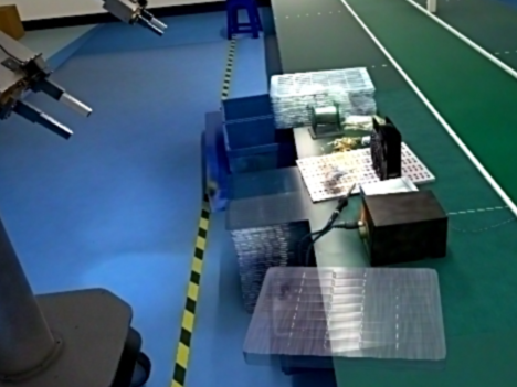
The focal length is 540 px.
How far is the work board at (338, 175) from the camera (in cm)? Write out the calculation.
Actual span ≈ 18.9 cm
Edges: (303, 182), (372, 169)
Apparent span = √((372 - 303)² + (182 - 169)²) = 70 px
Distance from the camera = focal length × actual span / apparent span = 540 × 18.9 / 70 = 145.8 cm
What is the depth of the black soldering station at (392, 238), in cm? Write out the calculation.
Actual span ≈ 15.4 cm
Edges: (387, 193), (396, 263)
Apparent span = √((396 - 387)² + (263 - 193)²) = 71 px
Distance from the camera = focal length × actual span / apparent span = 540 × 15.4 / 71 = 117.1 cm
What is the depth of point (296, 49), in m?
2.657
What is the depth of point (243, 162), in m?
2.843
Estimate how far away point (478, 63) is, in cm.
225.0
